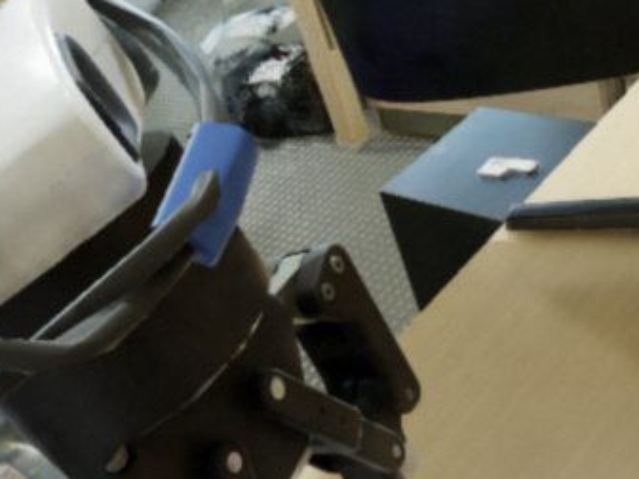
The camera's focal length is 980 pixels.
> For this image, is point (459, 2) less than 10 inches away from the camera?
A) Yes
B) No
B
> For this image, is point (622, 198) less than 52 inches away from the camera?
A) No
B) Yes
B
> For this image, is point (476, 236) less than 72 inches away from the camera?
A) No
B) Yes
B
> For this image, is point (434, 253) less than 100 inches away from the camera?
A) Yes
B) No
A
> For this image, is point (369, 259) less than 40 inches away from the camera?
A) Yes
B) No
B
